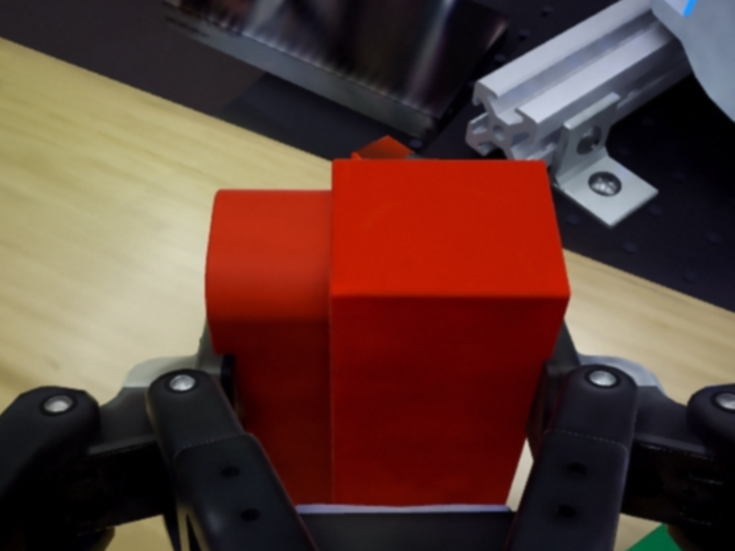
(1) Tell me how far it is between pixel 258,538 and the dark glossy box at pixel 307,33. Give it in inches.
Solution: 16.6in
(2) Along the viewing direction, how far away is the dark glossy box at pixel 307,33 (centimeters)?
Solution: 49.6cm
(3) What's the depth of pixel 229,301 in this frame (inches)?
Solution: 5.8in
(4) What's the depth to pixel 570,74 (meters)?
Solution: 0.437m
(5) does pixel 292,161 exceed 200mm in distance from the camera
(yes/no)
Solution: Yes
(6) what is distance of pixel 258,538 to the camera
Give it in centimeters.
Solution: 10.7cm
